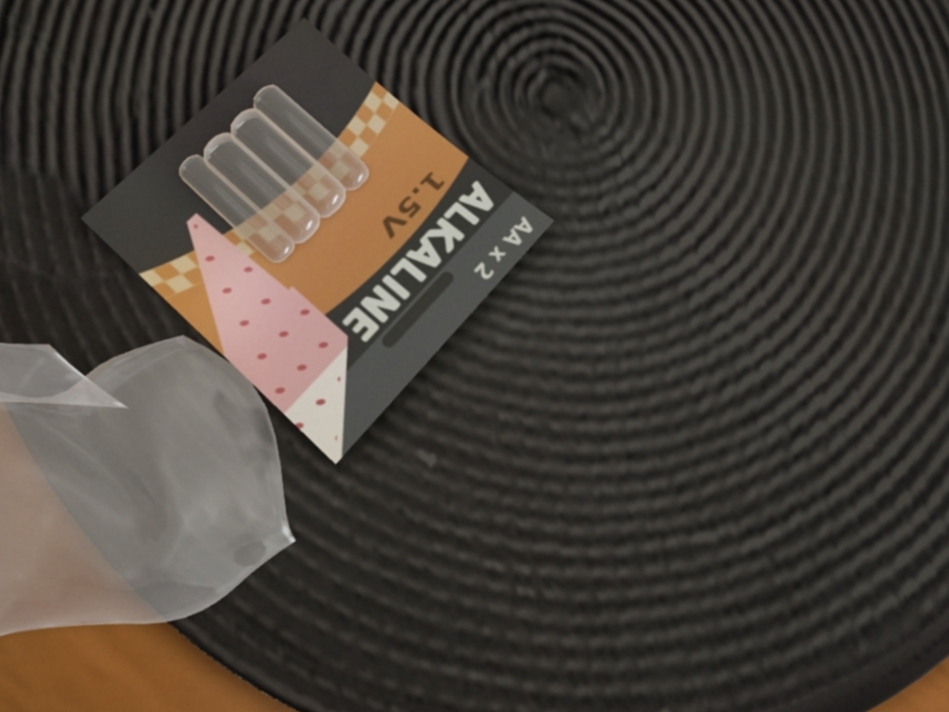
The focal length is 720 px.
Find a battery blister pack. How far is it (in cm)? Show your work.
Position in the image: (387, 248)
Endpoints: (201, 109), (444, 342)
Size in the image = sqrt((444 - 201)^2 + (342 - 109)^2) = 337 px
True size: about 10.7 cm
Depth = focal length * true size / size in the image = 720 * 10.7 / 337 = 22.9 cm
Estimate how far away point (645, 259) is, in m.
0.228
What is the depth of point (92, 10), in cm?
24.0
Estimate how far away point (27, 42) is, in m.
0.235
